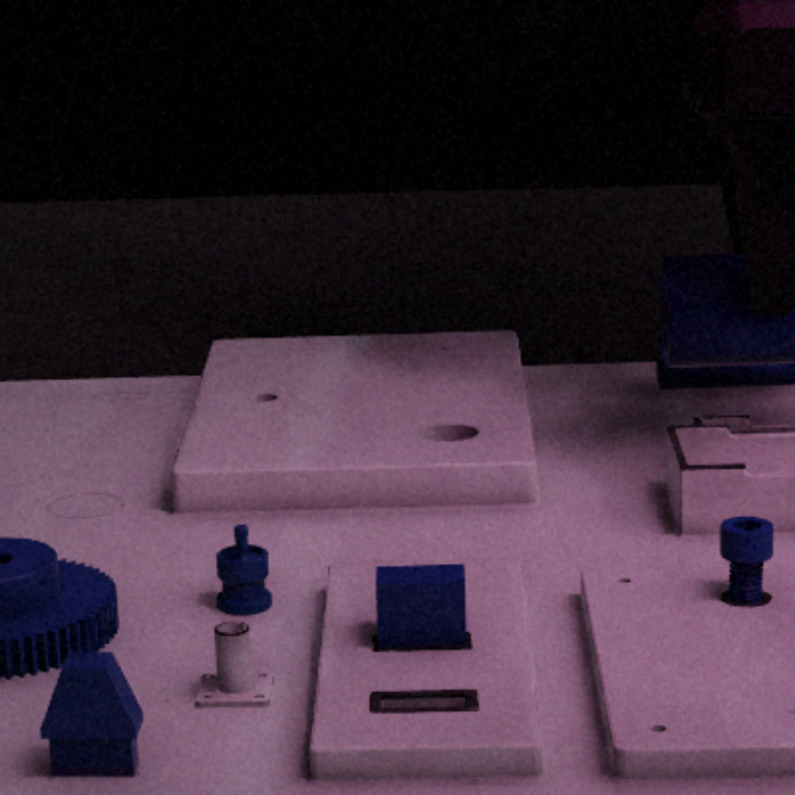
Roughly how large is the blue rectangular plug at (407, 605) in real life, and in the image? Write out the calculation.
True size ≈ 2.1 cm
Edge pixels: (376, 607), (464, 604)
Size in the image = √((464 − 376)² + (607 − 604)²) = 88 px
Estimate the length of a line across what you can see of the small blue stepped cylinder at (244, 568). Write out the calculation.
True size ≈ 2.3 cm
Edge pixels: (244, 524), (244, 615)
Size in the image = 615 − 524 = 91 px
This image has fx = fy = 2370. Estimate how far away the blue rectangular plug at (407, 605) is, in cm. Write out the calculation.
Depth = focal length × true size ÷ size in the image = 2370 × 2.1 ÷ 88 = 56.6 cm
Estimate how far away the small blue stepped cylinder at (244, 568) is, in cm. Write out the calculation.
Depth = focal length × true size ÷ size in the image = 2370 × 2.3 ÷ 91 = 59.9 cm
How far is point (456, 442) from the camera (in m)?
0.702
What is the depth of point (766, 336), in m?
0.707
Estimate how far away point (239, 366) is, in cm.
79.5
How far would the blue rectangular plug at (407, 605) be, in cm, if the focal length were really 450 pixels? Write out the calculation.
Depth = focal length × true size ÷ size in the image = 450 × 2.1 ÷ 88 = 10.7 cm
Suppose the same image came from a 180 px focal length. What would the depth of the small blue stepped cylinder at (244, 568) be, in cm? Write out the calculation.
Depth = focal length × true size ÷ size in the image = 180 × 2.3 ÷ 91 = 4.5 cm
